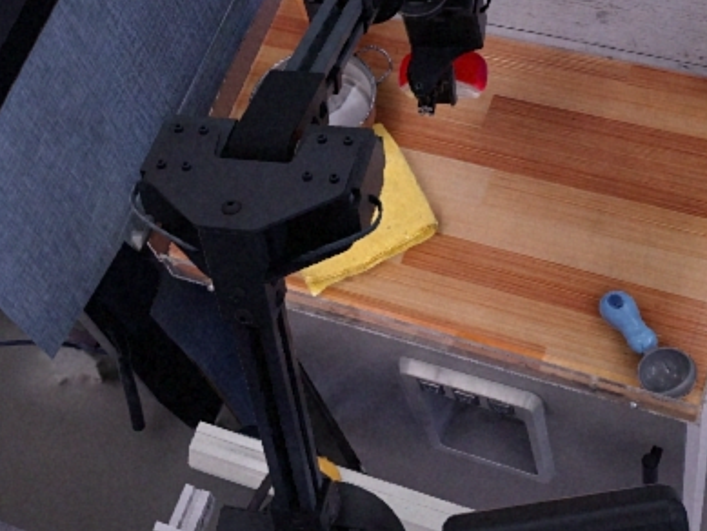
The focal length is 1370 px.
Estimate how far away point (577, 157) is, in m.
0.985
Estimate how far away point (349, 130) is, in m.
0.604
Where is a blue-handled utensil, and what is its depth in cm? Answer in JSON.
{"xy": [658, 366], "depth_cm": 89.5}
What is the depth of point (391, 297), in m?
0.973
